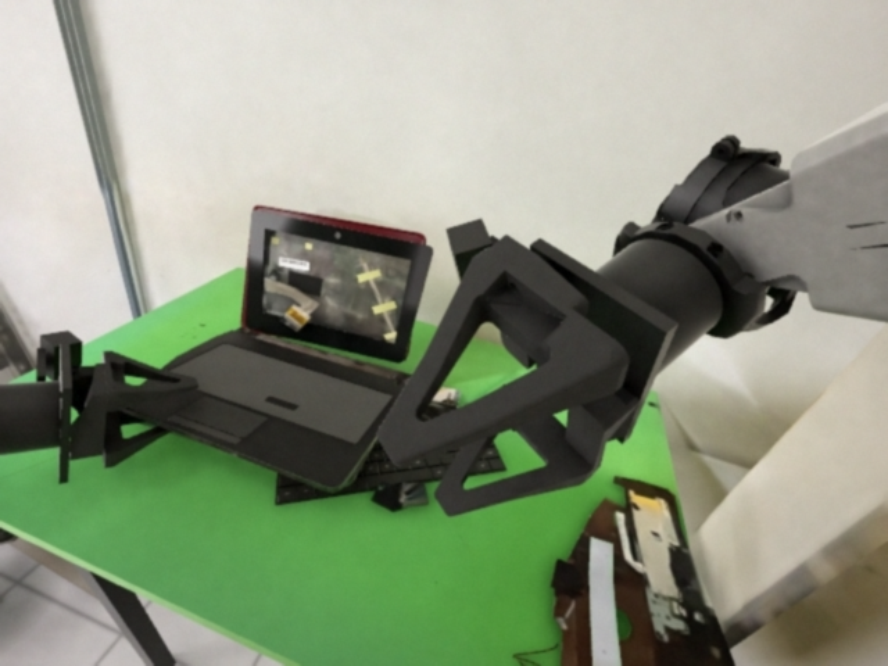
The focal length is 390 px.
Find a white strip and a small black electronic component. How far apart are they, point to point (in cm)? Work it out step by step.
White strip: at (605, 609), depth ~ 34.3 cm
Small black electronic component: at (383, 497), depth ~ 40.2 cm
Offset across the image ~ 21.6 cm
Depth offset = 40.2 - 34.3 = 5.9 cm
Distance = sqrt(offset across the image**2 + depth offset**2) = sqrt(21.6**2 + 5.9**2) = 22.4 cm
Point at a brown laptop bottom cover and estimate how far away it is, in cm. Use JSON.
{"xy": [665, 611], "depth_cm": 34.9}
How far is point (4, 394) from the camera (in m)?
0.305
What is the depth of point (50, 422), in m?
0.316
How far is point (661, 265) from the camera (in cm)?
17.5
